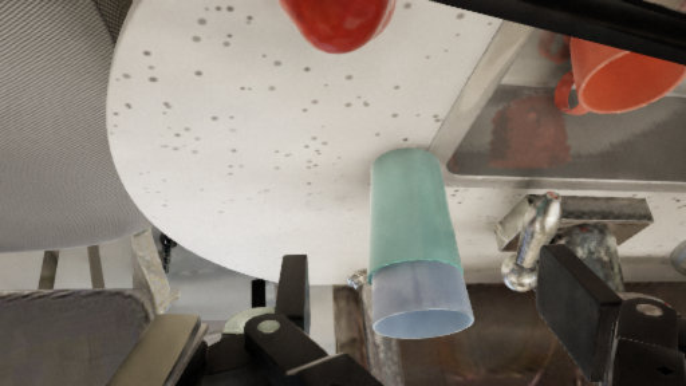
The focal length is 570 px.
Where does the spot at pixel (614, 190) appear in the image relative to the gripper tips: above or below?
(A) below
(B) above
(B)
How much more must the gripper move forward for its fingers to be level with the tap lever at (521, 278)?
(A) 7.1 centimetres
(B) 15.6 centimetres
(B)
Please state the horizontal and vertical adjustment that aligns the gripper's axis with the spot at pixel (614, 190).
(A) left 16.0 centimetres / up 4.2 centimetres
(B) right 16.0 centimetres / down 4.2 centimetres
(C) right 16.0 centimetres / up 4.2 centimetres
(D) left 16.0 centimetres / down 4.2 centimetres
(B)
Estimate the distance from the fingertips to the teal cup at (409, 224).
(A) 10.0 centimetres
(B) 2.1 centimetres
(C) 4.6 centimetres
(A)
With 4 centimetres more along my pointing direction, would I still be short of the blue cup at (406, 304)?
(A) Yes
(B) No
(A)
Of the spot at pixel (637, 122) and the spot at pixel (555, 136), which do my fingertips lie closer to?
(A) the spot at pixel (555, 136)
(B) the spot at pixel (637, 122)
(A)
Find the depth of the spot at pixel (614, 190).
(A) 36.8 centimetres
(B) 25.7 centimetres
(A)
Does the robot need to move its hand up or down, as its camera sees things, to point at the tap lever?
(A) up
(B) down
(B)
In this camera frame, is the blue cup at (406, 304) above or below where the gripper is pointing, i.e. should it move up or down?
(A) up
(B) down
(B)
